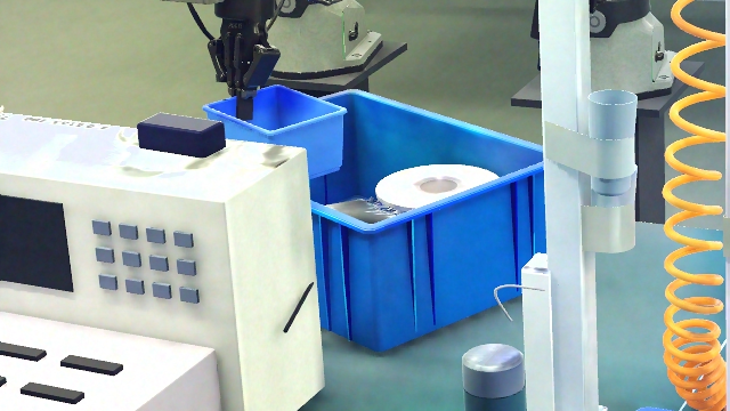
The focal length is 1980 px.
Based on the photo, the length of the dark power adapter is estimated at 0.10 m.
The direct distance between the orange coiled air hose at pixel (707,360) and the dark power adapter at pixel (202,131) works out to 0.60 m.
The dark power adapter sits 2.17 m from the camera.
